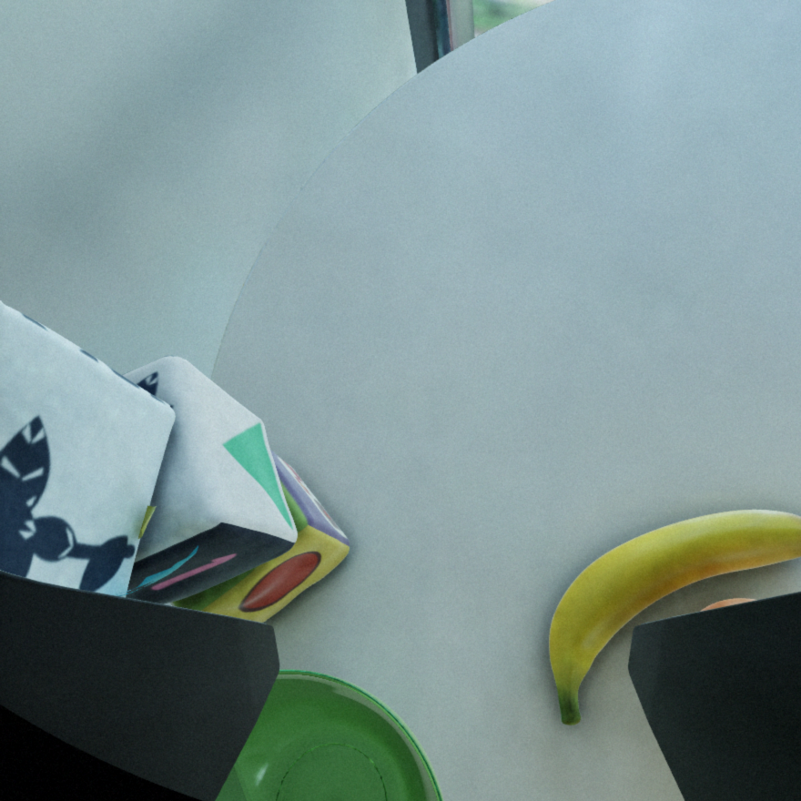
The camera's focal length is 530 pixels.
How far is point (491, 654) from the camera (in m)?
0.32
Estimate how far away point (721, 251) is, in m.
0.39
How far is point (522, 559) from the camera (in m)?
0.33
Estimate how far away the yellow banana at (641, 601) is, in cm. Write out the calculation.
Real span ≈ 15.2 cm
Endpoints: (551, 667), (768, 510)
Span in the image = √((768 − 551)² + (667 − 510)²) = 268 px
Distance = focal length × real span ÷ span in the image = 530 × 15.2 ÷ 268 = 30.1 cm
